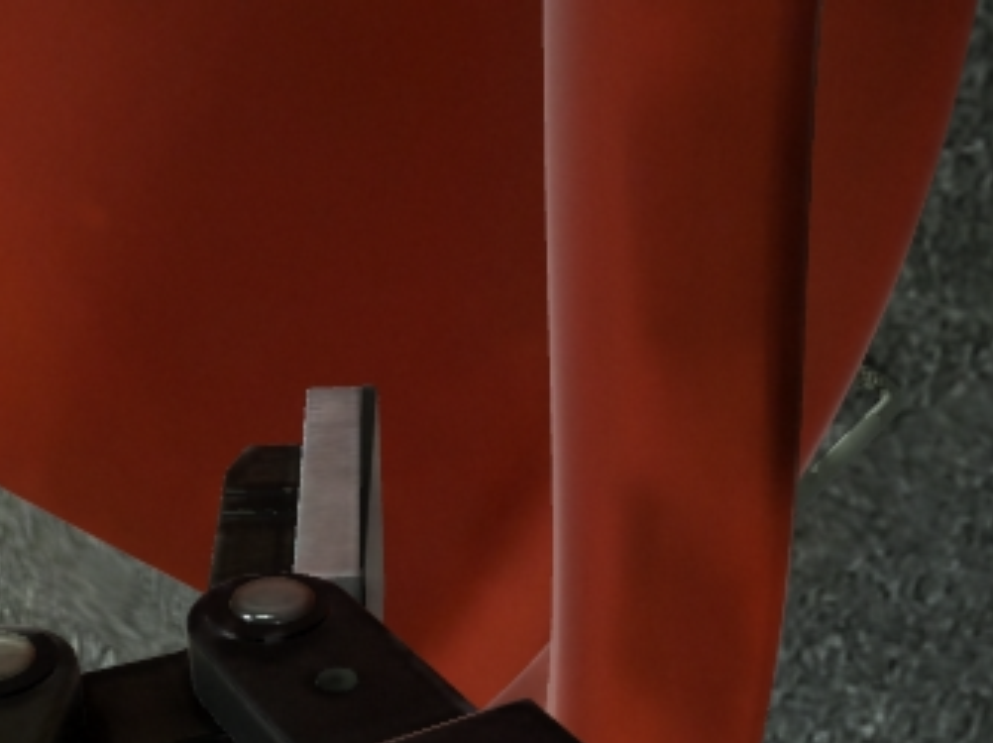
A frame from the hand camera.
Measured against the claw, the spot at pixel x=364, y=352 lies left.
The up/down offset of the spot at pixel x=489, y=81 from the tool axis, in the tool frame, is 6cm down.
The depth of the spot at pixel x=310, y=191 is 56cm.
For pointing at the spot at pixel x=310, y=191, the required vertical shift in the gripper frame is down.
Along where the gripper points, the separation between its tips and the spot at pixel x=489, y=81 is 37cm.
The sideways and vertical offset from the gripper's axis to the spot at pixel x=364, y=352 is 3cm left and 15cm down.
